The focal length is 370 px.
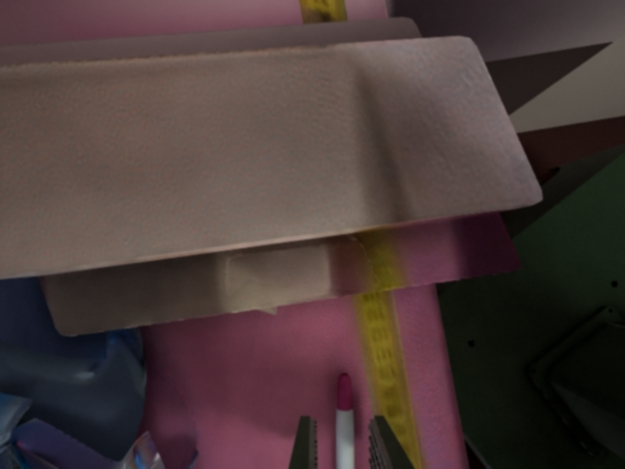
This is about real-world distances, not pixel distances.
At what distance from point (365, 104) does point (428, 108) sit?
2.3 cm

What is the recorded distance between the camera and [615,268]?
62.2 cm

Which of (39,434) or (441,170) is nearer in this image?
(441,170)

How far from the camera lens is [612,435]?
0.513 metres

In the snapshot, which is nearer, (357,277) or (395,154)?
(395,154)

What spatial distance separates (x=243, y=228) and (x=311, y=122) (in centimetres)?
4.6

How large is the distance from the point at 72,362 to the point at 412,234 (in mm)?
177

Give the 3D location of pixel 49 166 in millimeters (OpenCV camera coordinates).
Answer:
(-96, -25, 133)

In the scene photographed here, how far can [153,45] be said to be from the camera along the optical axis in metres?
0.173

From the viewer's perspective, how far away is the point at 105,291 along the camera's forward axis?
0.548ft

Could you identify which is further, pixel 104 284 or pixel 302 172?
pixel 104 284

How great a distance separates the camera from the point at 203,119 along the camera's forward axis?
13.5 centimetres

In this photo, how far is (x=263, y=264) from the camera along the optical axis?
16.6cm

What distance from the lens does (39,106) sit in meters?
0.134

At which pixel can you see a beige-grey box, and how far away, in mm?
[258, 149], 135 mm

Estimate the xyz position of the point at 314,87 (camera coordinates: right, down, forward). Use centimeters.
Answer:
(0.1, -5.4, 13.5)

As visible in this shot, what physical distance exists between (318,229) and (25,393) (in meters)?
0.168

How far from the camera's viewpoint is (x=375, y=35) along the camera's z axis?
0.174 meters
